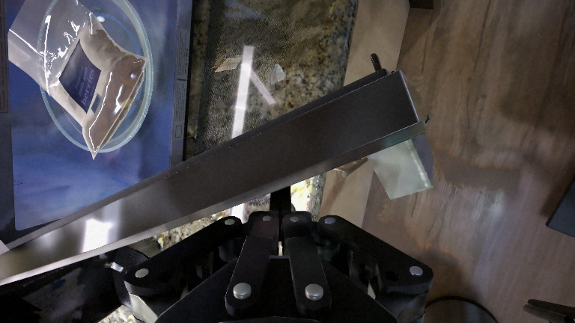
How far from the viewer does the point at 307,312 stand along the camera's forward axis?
0.378 feet

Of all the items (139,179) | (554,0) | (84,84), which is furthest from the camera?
(554,0)

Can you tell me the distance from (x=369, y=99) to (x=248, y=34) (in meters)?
0.38

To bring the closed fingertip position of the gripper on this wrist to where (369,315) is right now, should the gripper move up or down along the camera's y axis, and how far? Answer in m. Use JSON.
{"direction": "down", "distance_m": 0.033}

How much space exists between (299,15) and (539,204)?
108.6cm

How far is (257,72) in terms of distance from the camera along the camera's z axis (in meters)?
0.48

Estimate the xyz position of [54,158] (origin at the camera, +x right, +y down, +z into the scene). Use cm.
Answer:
(-40.1, -0.6, 57.8)

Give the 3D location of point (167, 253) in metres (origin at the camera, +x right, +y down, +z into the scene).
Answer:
(-0.052, 0.040, 0.146)

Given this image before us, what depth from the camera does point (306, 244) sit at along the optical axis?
14.7cm

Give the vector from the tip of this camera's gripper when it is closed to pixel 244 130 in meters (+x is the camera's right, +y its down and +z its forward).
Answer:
(-0.061, -0.067, 0.283)

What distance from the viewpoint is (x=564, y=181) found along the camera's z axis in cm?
105.6

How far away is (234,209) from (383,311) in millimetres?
428

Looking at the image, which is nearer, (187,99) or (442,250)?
(187,99)

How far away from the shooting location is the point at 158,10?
46.8 centimetres

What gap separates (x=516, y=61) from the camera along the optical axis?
1.06m

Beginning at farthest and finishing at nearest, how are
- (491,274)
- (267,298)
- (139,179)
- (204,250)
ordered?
(491,274) → (139,179) → (204,250) → (267,298)

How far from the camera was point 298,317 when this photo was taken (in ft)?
0.38

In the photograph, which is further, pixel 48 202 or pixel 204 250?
pixel 48 202

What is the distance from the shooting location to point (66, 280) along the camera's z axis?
1.761ft

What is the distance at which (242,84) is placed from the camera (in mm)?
492

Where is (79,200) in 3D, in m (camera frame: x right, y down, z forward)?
(-0.261, 0.049, 0.422)

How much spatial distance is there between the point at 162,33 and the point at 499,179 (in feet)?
3.71

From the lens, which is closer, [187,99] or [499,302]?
[187,99]

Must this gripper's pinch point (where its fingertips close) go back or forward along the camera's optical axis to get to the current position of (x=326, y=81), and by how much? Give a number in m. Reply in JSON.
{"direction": "forward", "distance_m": 0.224}

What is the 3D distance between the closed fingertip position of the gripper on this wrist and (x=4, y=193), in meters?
0.27

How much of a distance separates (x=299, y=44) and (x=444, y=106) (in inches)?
34.99

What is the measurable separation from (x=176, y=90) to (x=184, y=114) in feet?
0.13
